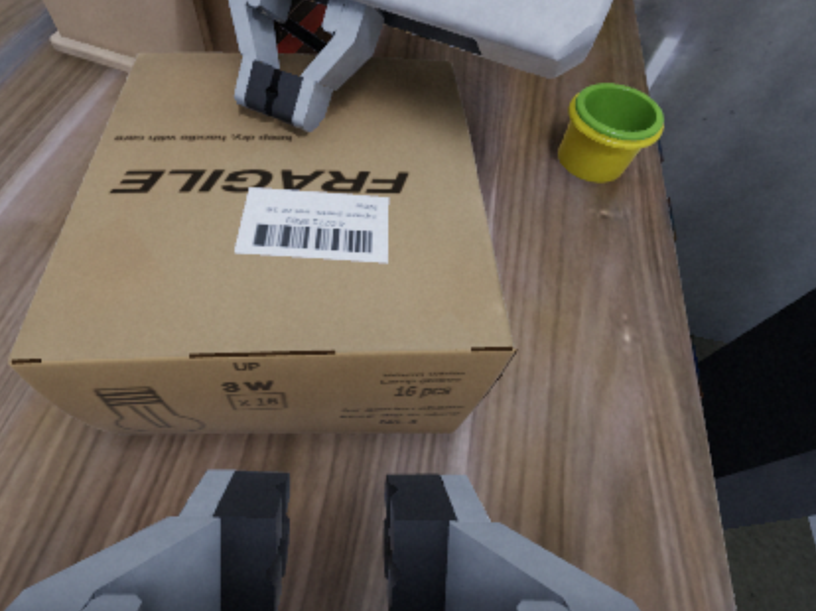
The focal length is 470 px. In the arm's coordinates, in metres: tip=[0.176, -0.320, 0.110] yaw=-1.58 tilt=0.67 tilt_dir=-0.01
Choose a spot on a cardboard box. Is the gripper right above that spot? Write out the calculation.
Cardboard box: at (204, 200)
Where the gripper would land: (339, 549)
Error right in the image ≈ -0.051 m
Error up in the image ≈ 0.103 m
Image right, in the arm's axes = (cos(yaw), sin(yaw)) = (cos(-1.58), sin(-1.58)) = (-0.009, -1.000)
Image up, in the arm's axes = (-sin(yaw), cos(yaw)) = (1.000, -0.009)
Move = error right × image right + error up × image up = -0.051 × (-0.009, -1.000) + 0.103 × (1.000, -0.009) = (0.103, 0.050) m
Target = tip + move = (0.176, -0.320) + (0.103, 0.050) = (0.279, -0.270) m
Distance to move = √(0.103² + 0.050²) = 0.114 m
Lined up (within 0.02 m)? 0.114 ≥ 0.02, so no
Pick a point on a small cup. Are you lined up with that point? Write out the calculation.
Small cup: at (633, 109)
Where the gripper would land: (339, 549)
Error right in the image ≈ 0.176 m
Error up in the image ≈ 0.241 m
Image right, in the arm's axes = (cos(yaw), sin(yaw)) = (cos(-1.58), sin(-1.58)) = (-0.009, -1.000)
Image up, in the arm's axes = (-sin(yaw), cos(yaw)) = (1.000, -0.009)
Move = error right × image right + error up × image up = 0.176 × (-0.009, -1.000) + 0.241 × (1.000, -0.009) = (0.239, -0.178) m
Target = tip + move = (0.176, -0.320) + (0.239, -0.178) = (0.415, -0.498) m
Distance to move = √(0.239² + (-0.178)²) = 0.298 m
Lined up (within 0.02 m)? 0.298 ≥ 0.02, so no
